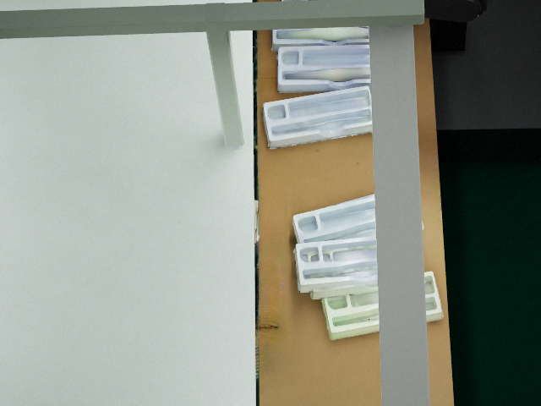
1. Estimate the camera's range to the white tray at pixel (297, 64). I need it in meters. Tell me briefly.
Somewhere near 4.68 m.
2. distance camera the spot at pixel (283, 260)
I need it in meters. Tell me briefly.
It's 4.53 m away.
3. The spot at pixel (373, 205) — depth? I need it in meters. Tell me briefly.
About 4.52 m.
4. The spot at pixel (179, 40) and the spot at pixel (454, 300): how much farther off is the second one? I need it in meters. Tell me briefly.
1.12 m farther.
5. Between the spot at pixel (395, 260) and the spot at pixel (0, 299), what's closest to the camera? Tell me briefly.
I'd say the spot at pixel (395, 260).
